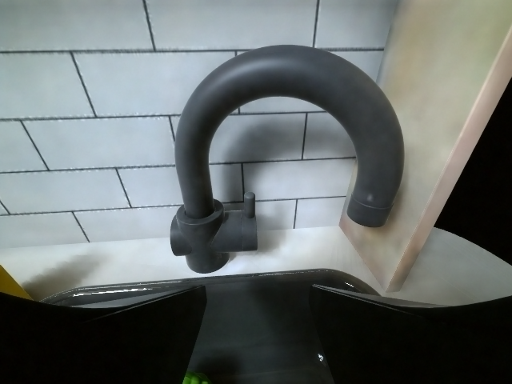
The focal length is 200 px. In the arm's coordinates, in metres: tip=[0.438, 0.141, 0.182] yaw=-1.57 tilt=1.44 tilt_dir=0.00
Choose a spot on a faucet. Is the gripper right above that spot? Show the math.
Faucet: at (198, 242)
Going straight down, the gripper lands at: (259, 371)
Error right in the image ≈ -0.041 m
Error up in the image ≈ 0.039 m
Image right, in the arm's axes = (cos(yaw), sin(yaw)) = (cos(-1.57), sin(-1.57)) = (0.001, -1.000)
Image up, in the arm's axes = (-sin(yaw), cos(yaw)) = (1.000, 0.001)
Move = error right * image right + error up * image up = -0.041 * (0.001, -1.000) + 0.039 * (1.000, 0.001) = (0.039, 0.041) m
Goal = tip + move = (0.438, 0.141) + (0.039, 0.041) = (0.477, 0.182) m
Distance to move = sqrt(0.039^2 + 0.041^2) = 0.057 m
Lined up (within 0.02 m)? 0.057 >= 0.02, so no
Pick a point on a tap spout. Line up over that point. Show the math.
Tap spout: at (384, 150)
Going straight down, the gripper lands at: (259, 371)
Error right in the image ≈ 0.057 m
Error up in the image ≈ 0.021 m
Image right, in the arm's axes = (cos(yaw), sin(yaw)) = (cos(-1.57), sin(-1.57)) = (0.001, -1.000)
Image up, in the arm's axes = (-sin(yaw), cos(yaw)) = (1.000, 0.001)
Move = error right * image right + error up * image up = 0.057 * (0.001, -1.000) + 0.021 * (1.000, 0.001) = (0.021, -0.057) m
Goal = tip + move = (0.438, 0.141) + (0.021, -0.057) = (0.459, 0.084) m
Distance to move = sqrt(0.021^2 + (-0.057)^2) = 0.061 m
Lined up before the move (within 0.02 m)? 0.061 >= 0.02, so no
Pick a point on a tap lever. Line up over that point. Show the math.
Tap lever: at (246, 218)
Going straight down, the gripper lands at: (259, 371)
Error right in the image ≈ -0.008 m
Error up in the image ≈ 0.054 m
Image right, in the arm's axes = (cos(yaw), sin(yaw)) = (cos(-1.57), sin(-1.57)) = (0.001, -1.000)
Image up, in the arm's axes = (-sin(yaw), cos(yaw)) = (1.000, 0.001)
Move = error right * image right + error up * image up = -0.008 * (0.001, -1.000) + 0.054 * (1.000, 0.001) = (0.054, 0.008) m
Goal = tip + move = (0.438, 0.141) + (0.054, 0.008) = (0.492, 0.149) m
Distance to move = sqrt(0.054^2 + 0.008^2) = 0.055 m
Lined up before the move (within 0.02 m)? 0.055 >= 0.02, so no
